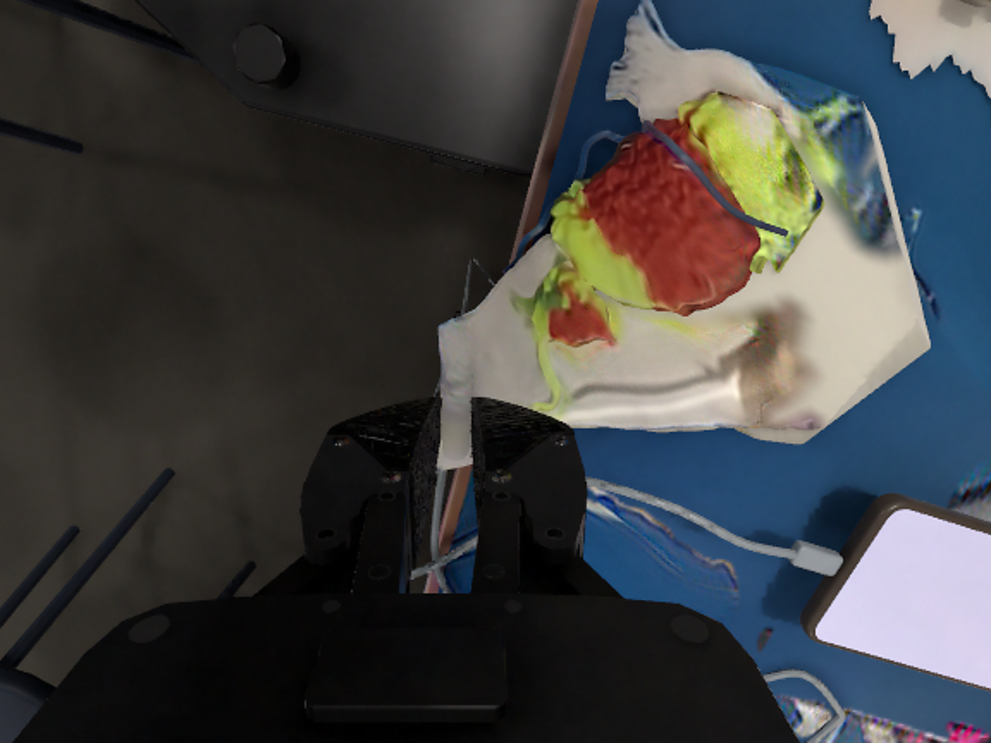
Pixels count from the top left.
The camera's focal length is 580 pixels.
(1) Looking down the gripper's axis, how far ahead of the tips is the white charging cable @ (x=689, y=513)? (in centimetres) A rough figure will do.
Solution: 1
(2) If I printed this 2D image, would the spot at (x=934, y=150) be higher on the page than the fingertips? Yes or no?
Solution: Yes
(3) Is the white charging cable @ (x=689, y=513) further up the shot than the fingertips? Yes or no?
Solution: No
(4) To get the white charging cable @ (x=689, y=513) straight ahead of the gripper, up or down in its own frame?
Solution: down
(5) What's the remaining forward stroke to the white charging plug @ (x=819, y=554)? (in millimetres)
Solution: 7
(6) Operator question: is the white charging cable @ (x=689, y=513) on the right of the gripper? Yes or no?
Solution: Yes
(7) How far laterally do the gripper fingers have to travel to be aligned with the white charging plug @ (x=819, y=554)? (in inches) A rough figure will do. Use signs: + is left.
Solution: -6
